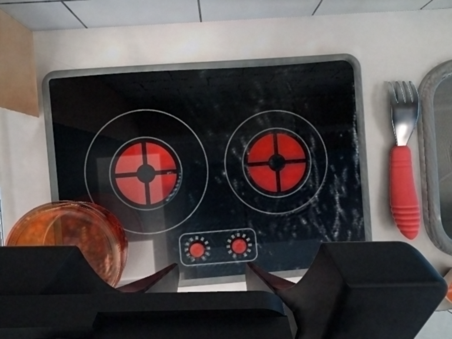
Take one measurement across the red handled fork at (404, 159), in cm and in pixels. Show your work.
True size: about 13.6 cm
Edges: (403, 81), (406, 237)
Size in pixels = sqrt((406 - 403)^2 + (237 - 81)^2) = 156 px
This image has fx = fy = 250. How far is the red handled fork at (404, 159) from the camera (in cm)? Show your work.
Distance from the camera = focal length * true size / size in pixels = 250 * 13.6 / 156 = 21.8 cm
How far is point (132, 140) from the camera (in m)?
0.217
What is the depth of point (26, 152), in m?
0.218
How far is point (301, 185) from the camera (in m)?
0.222
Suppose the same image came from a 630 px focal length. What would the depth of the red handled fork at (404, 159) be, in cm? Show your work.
Distance from the camera = focal length * true size / size in pixels = 630 * 13.6 / 156 = 54.9 cm
